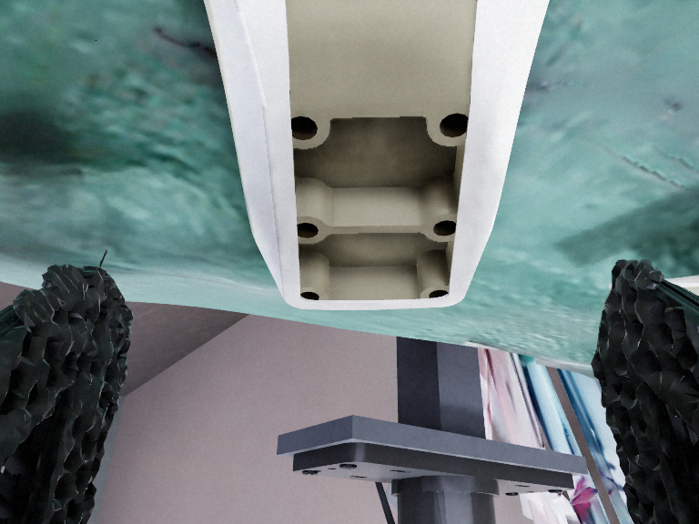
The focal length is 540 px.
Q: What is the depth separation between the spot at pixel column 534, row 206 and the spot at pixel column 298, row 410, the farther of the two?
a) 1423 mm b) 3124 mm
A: a)
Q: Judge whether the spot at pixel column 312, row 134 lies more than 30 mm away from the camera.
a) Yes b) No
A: a)
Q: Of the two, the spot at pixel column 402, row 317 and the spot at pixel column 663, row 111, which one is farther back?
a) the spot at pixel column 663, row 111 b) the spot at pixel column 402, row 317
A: b)
